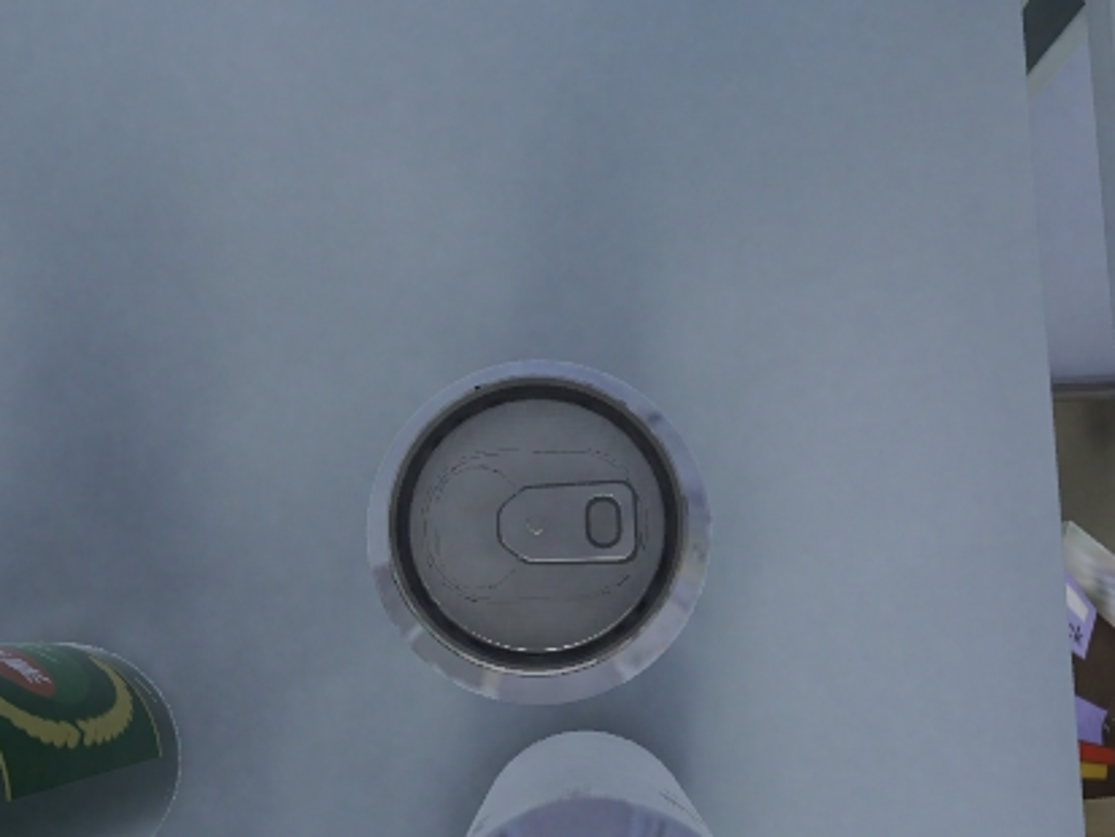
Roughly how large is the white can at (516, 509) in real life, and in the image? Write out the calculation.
Real size: about 6.5 cm
Opposite edges: (417, 410), (661, 654)
Size in the image = sqrt((661 - 417)^2 + (654 - 410)^2) = 345 px
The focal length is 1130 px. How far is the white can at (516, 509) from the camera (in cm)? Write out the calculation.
Depth = focal length * real size / size in the image = 1130 * 6.5 / 345 = 21.3 cm
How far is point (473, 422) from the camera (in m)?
0.21
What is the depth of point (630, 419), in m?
0.20
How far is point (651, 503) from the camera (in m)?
0.20
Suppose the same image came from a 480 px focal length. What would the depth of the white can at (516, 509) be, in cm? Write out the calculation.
Depth = focal length * real size / size in the image = 480 * 6.5 / 345 = 9.0 cm
